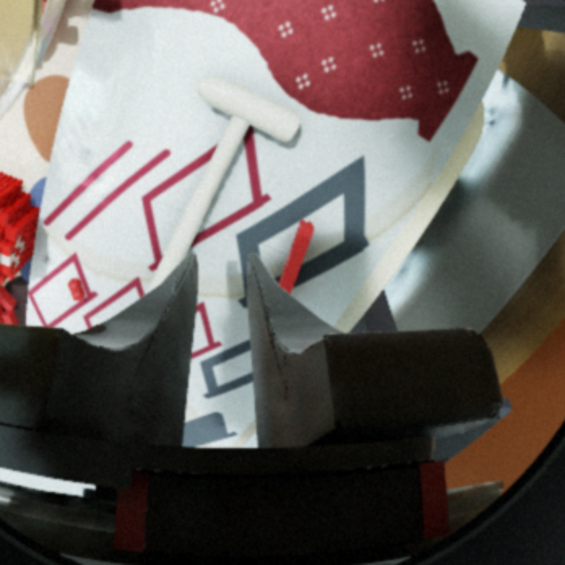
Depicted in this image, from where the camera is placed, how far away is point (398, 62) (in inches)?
6.24

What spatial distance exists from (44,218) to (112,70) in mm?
97

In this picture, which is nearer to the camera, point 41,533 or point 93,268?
point 41,533

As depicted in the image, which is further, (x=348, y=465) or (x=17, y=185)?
(x=17, y=185)

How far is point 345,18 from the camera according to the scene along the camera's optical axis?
0.147 meters

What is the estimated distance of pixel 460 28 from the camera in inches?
5.86

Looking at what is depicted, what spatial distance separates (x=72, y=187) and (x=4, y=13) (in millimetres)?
108

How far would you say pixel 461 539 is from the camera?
0.51 inches

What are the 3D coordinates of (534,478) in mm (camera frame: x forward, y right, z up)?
(13, 10, -8)

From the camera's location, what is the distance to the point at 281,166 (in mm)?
188

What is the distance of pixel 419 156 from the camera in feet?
0.607

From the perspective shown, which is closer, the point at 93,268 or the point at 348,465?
the point at 348,465

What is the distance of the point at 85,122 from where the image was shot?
0.170 metres

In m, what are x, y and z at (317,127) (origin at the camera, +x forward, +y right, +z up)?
(0.177, 0.017, 0.071)

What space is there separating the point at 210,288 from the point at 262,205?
6.1 cm

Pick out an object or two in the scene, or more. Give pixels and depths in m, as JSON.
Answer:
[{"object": "red brick bar", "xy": [288, 271], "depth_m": 0.215}, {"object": "white hammer", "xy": [219, 91], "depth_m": 0.154}]

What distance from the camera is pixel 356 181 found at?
19.3cm

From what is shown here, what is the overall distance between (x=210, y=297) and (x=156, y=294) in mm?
131
